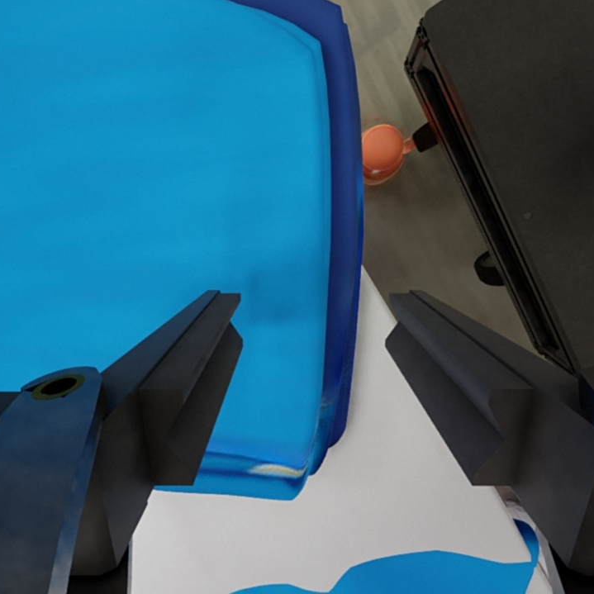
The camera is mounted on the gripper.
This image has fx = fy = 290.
Prompt: Lateral offset direction of pixel (x=503, y=573) relative to the TCP: left or right? Answer in a sentence.
Response: To line up with pixel (x=503, y=573), the gripper must shift right.

Prompt: from the fingertips, is pixel (x=320, y=16) under 58 millimetres away
Return a boolean.
Response: False

Prompt: What is the remaining forward travel for the fingers to reach pixel (x=503, y=573) (mm)? Answer in a sentence.
Response: In the gripper's forward direction, the gap from the tips to pixel (x=503, y=573) measures 27 millimetres.

